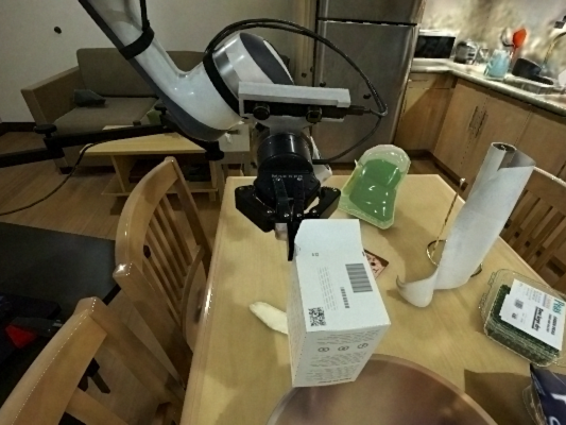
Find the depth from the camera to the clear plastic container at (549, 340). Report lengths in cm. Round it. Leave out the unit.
46
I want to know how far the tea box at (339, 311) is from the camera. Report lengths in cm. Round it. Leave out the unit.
24
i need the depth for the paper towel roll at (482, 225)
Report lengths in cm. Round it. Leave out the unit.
52
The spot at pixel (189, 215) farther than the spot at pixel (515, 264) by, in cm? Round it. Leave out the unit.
29
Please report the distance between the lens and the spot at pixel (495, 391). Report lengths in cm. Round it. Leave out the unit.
45
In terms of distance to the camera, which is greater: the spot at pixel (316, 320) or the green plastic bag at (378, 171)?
green plastic bag at (378, 171)
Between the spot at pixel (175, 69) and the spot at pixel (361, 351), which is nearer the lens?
spot at pixel (361, 351)
